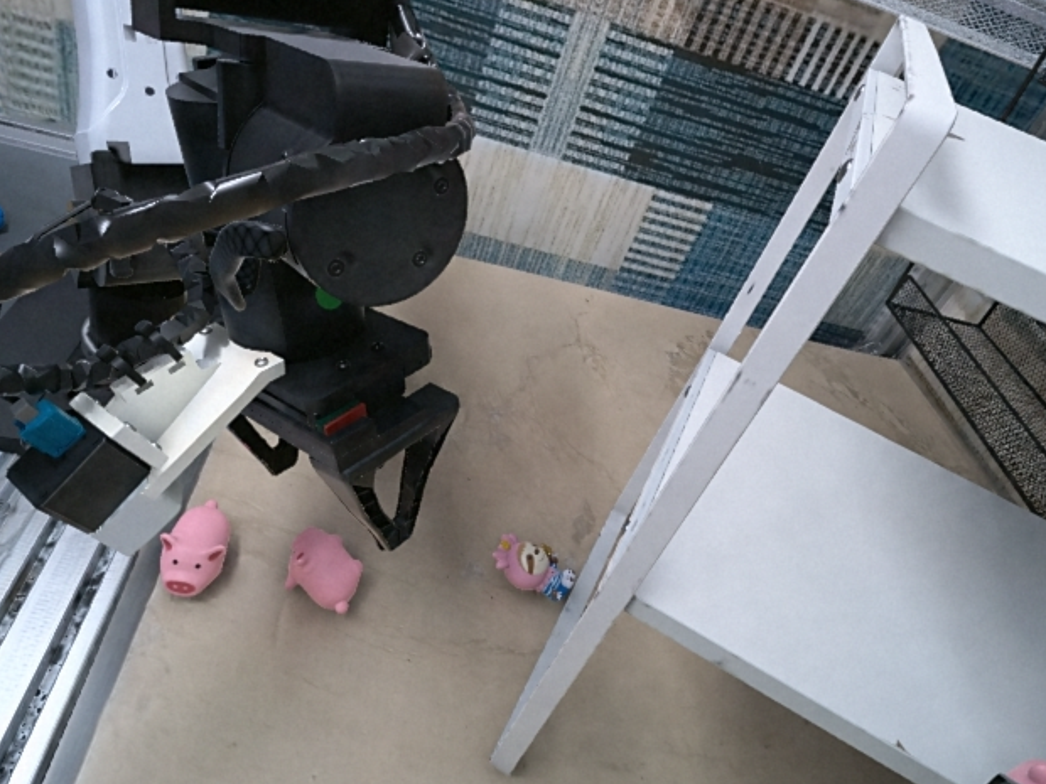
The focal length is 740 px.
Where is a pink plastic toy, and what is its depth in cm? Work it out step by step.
Pixel: (339, 575)
Endpoints: (290, 556), (357, 582)
Size in pixels = √((357 − 290)² + (582 − 556)²) = 72 px
True size ≈ 4.0 cm
Distance = focal length × true size ÷ size in pixels = 740 × 4.0 ÷ 72 = 41.1 cm
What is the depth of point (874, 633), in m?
0.30
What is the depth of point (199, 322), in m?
0.28
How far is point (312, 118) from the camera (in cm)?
20.5
